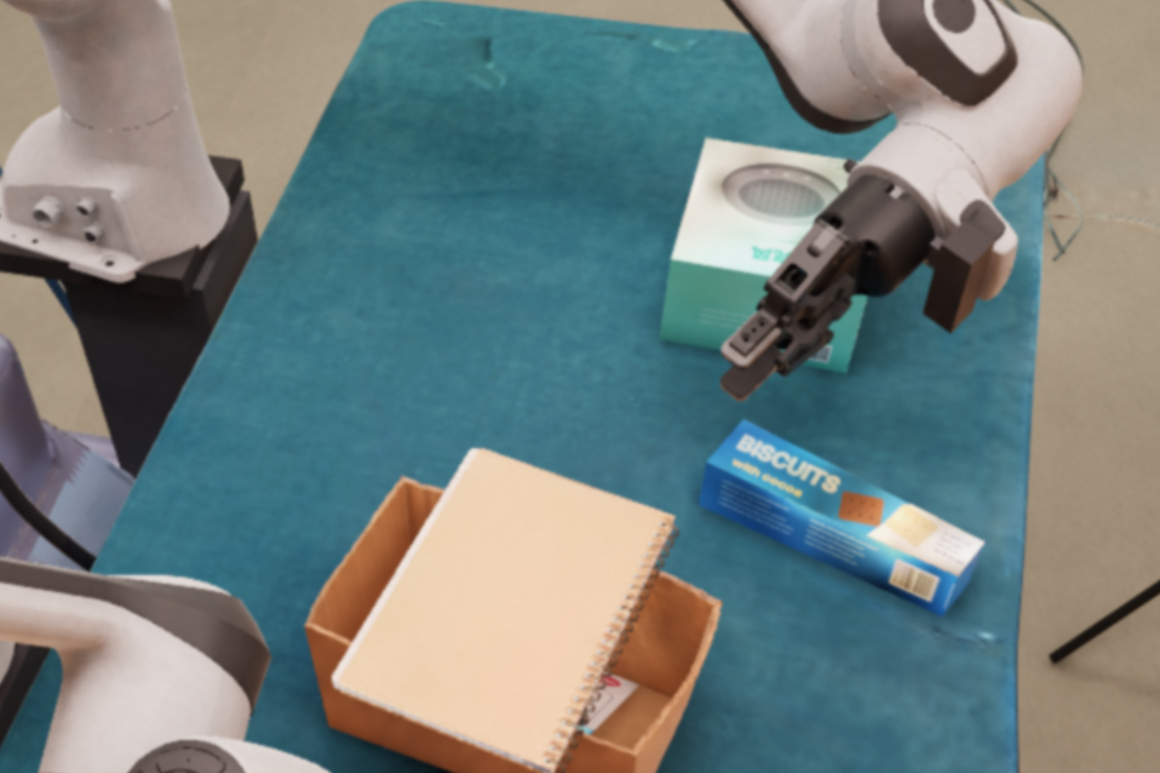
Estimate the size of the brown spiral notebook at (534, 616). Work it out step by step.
True size ≈ 15.8 cm
Edges: (405, 555), (614, 655)
Size in pixels = √((614 − 405)² + (655 − 555)²) = 232 px
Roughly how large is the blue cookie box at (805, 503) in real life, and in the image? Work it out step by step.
True size ≈ 21.6 cm
Edges: (711, 456), (967, 584)
Size in pixels = √((967 − 711)² + (584 − 456)²) = 286 px
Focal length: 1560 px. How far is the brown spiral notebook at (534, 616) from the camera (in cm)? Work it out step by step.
Depth = focal length × true size / size in pixels = 1560 × 15.8 / 232 = 106.2 cm
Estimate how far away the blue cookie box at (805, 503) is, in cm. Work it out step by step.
Depth = focal length × true size / size in pixels = 1560 × 21.6 / 286 = 117.8 cm
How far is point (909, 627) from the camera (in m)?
1.19
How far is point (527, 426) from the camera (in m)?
1.32
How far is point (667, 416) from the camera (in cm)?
132.6
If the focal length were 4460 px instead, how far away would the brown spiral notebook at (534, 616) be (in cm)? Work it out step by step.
Depth = focal length × true size / size in pixels = 4460 × 15.8 / 232 = 303.7 cm
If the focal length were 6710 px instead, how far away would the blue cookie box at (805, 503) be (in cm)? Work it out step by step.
Depth = focal length × true size / size in pixels = 6710 × 21.6 / 286 = 506.8 cm
